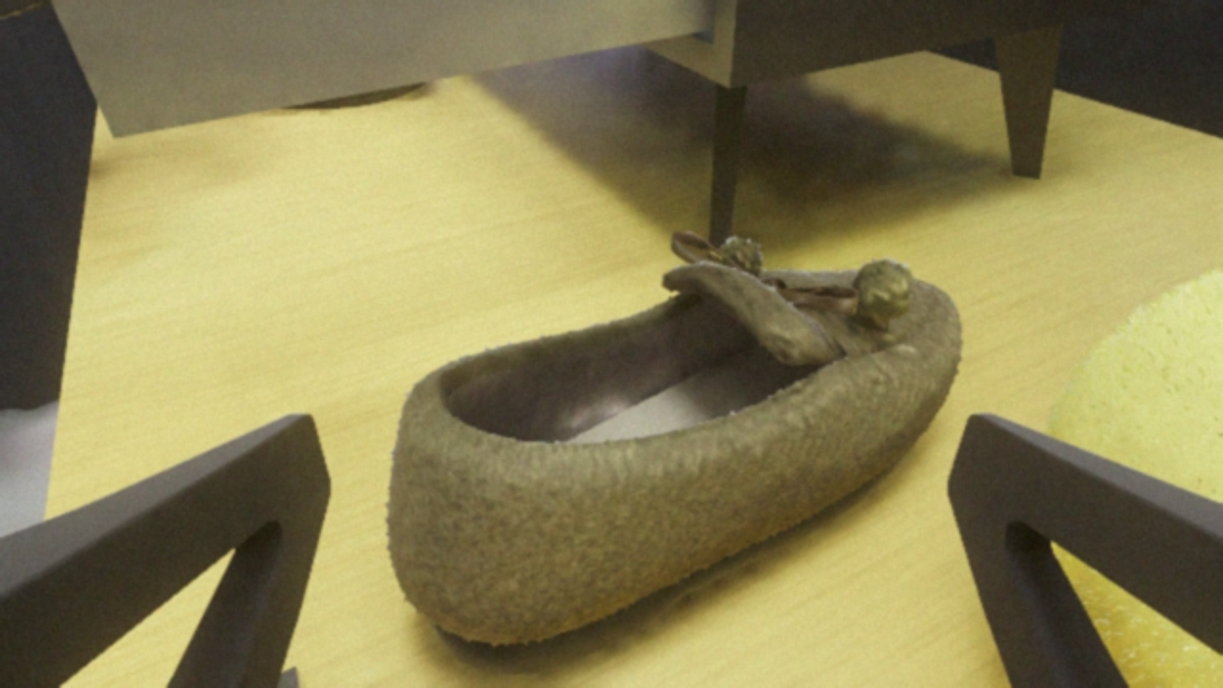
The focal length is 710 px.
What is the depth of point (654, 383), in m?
0.274
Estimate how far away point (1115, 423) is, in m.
0.165
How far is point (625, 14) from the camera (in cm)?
30.3
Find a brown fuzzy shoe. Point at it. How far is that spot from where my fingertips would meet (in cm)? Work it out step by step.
Where the fingertips would meet: pixel (639, 449), depth ≈ 10.0 cm
Brown fuzzy shoe: pixel (629, 417), depth ≈ 26.3 cm
Ahead = object depth - fingertip depth = 26.3 - 10.0 = 16.3 cm
Right of the fingertips ≈ 0.3 cm
Down from the fingertips ≈ 1.2 cm
Total distance = √(ahead² + right² + down²) = √(16.3² + 0.3² + 1.2²) = 16.3 cm
